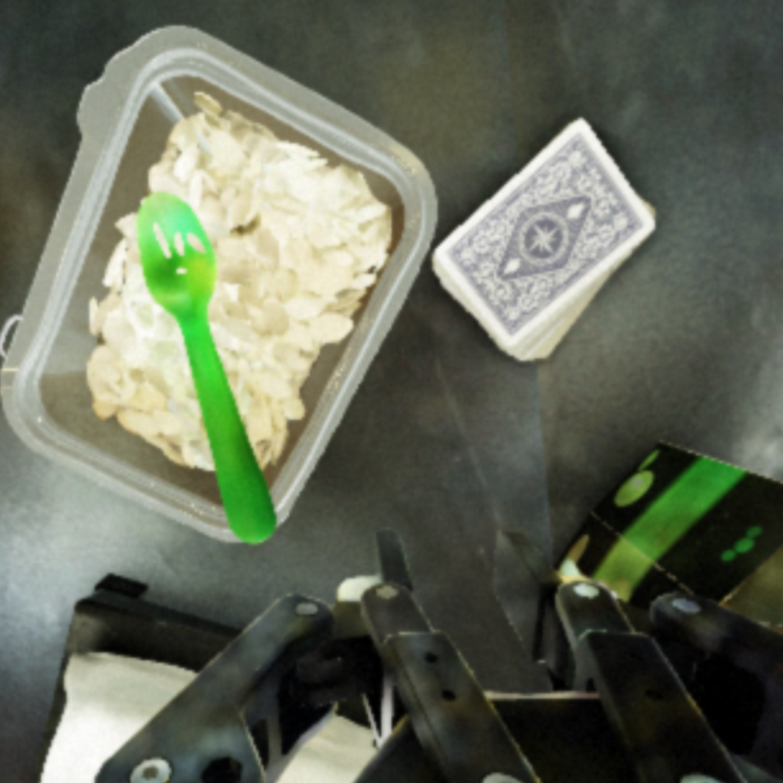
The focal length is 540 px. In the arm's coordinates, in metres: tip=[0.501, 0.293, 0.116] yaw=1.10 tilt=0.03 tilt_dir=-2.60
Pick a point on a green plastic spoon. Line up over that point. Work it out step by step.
Green plastic spoon: at (177, 300)
Going straight down, the gripper lands at: (401, 445)
Offset right in the picture: about -0.107 m
Offset up in the picture: about 0.078 m
Picture right, in the arm's axes = (cos(yaw), sin(yaw)) = (cos(1.10), sin(1.10)) = (0.454, 0.891)
Picture up, in the arm's axes = (-sin(yaw), cos(yaw)) = (-0.891, 0.454)
Move = offset right * picture right + offset up * picture up = -0.107 * (0.454, 0.891) + 0.078 * (-0.891, 0.454) = (-0.118, -0.060) m
Target = tip + move = (0.501, 0.293) + (-0.118, -0.060) = (0.383, 0.233) m
Distance to move = sqrt((-0.118)^2 + (-0.060)^2) = 0.132 m
Lined up to begin with (within 0.02 m)? 0.132 >= 0.02, so no
